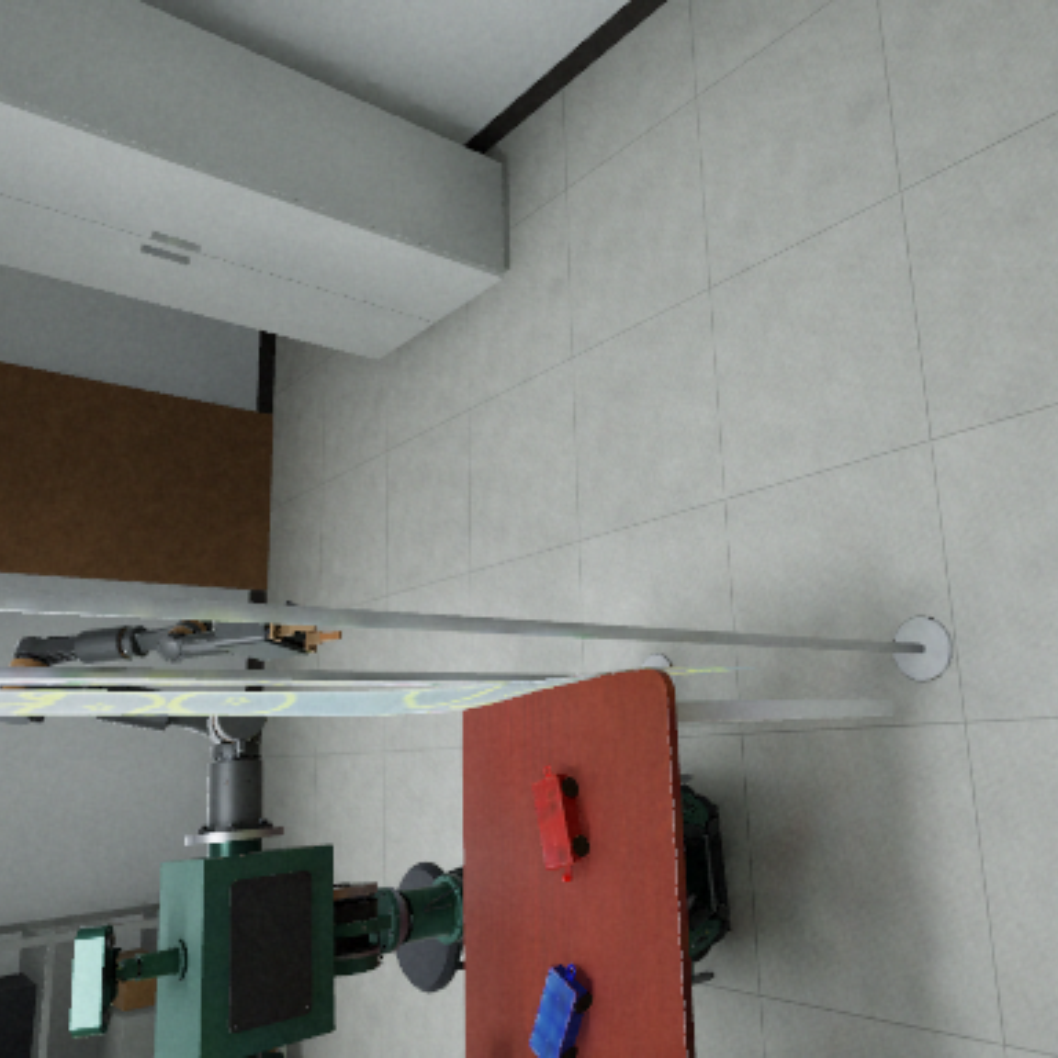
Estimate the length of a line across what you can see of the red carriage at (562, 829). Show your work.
Real span ≈ 17.7 cm
Opposite edges: (553, 774), (571, 881)
Span in the image = √((571 − 553)² + (881 − 774)²) = 109 px
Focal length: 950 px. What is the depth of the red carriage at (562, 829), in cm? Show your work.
Distance = focal length × real span ÷ span in the image = 950 × 17.7 ÷ 109 = 154.3 cm
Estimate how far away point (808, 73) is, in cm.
243.9
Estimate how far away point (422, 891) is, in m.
1.932
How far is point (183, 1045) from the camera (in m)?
1.551
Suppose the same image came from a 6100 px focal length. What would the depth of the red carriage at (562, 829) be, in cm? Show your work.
Distance = focal length × real span ÷ span in the image = 6100 × 17.7 ÷ 109 = 990.6 cm
